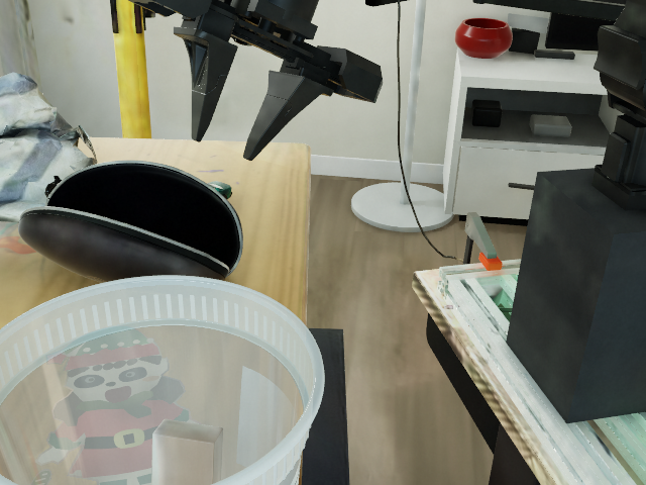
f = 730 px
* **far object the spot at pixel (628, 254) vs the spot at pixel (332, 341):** spot at pixel (332, 341)
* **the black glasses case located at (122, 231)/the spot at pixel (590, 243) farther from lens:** spot at pixel (590, 243)
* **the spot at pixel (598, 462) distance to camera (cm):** 71.6
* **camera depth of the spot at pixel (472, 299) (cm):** 94.9
